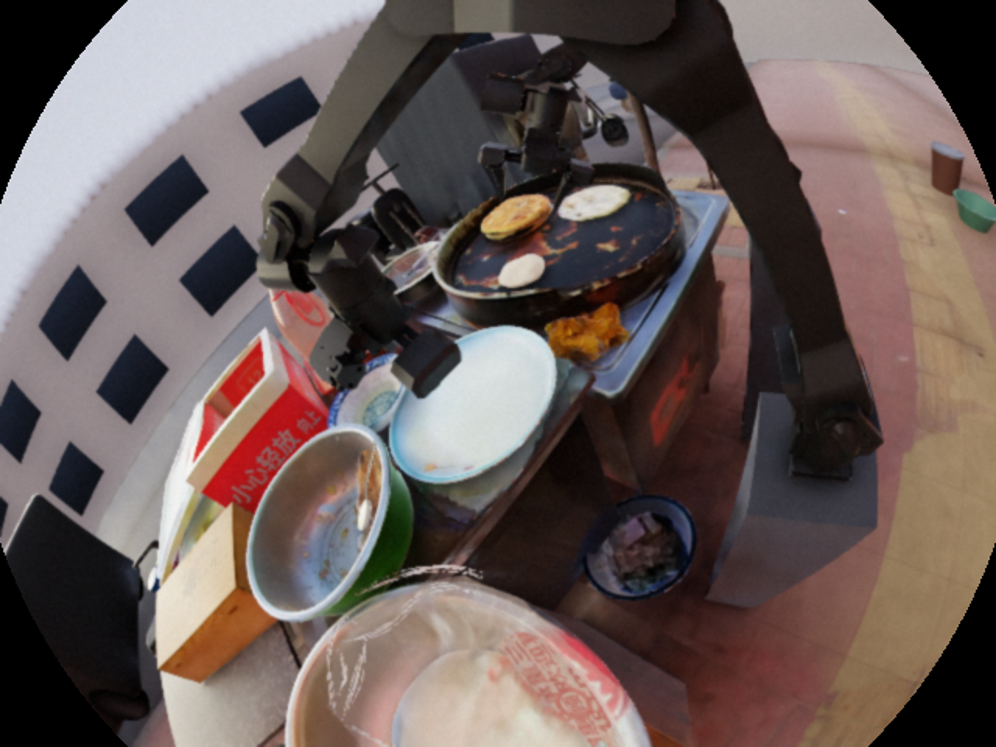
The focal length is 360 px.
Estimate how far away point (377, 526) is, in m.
0.312
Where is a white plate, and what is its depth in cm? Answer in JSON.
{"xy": [422, 436], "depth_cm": 50.7}
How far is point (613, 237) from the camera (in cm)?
64.3
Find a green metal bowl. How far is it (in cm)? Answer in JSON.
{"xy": [301, 550], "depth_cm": 43.6}
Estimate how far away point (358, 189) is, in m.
0.244
